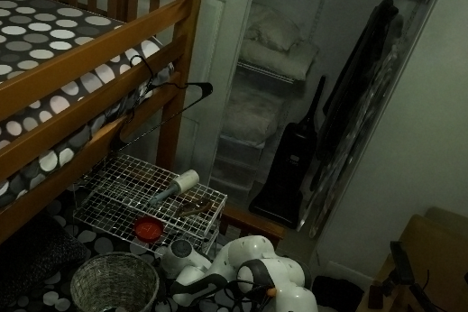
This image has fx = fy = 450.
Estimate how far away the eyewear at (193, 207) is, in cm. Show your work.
Real size ≈ 14.0 cm
Endpoints: (175, 213), (210, 202)
Apparent size = sqrt((210 - 175)^2 + (213 - 202)^2) = 37 px
Depth = focal length * real size / apparent size = 450 * 14.0 / 37 = 170.3 cm
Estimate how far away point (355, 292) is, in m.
2.862
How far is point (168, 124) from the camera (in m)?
1.883
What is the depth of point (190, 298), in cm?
142.9
